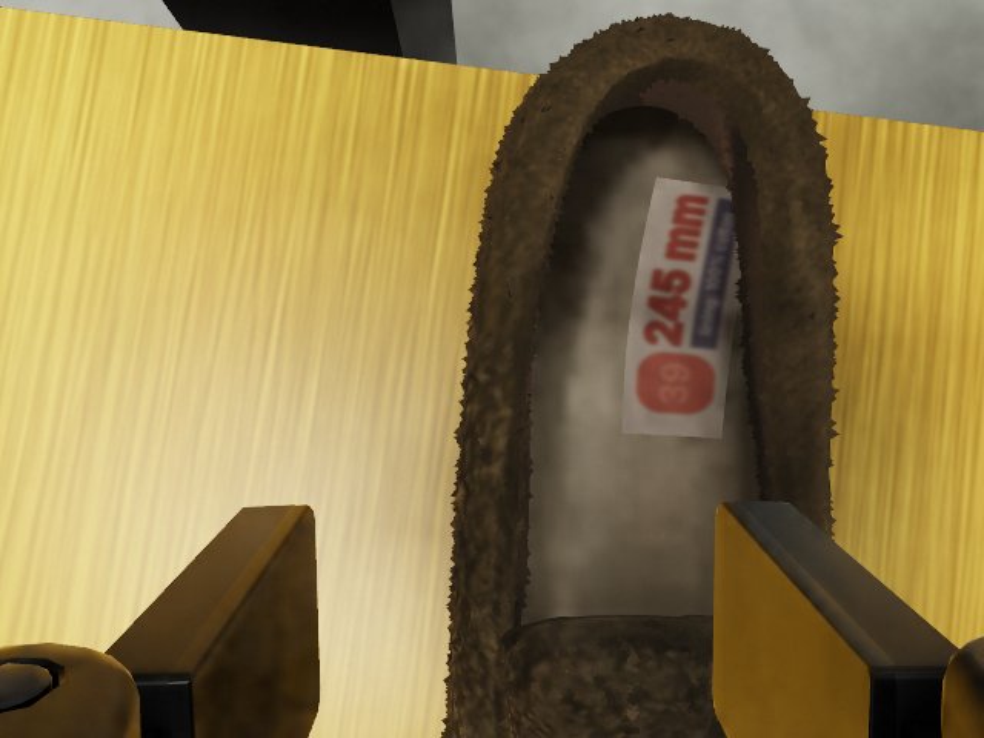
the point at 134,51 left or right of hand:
left
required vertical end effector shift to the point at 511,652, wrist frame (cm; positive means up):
-4
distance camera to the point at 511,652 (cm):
16
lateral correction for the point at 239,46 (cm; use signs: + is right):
-7
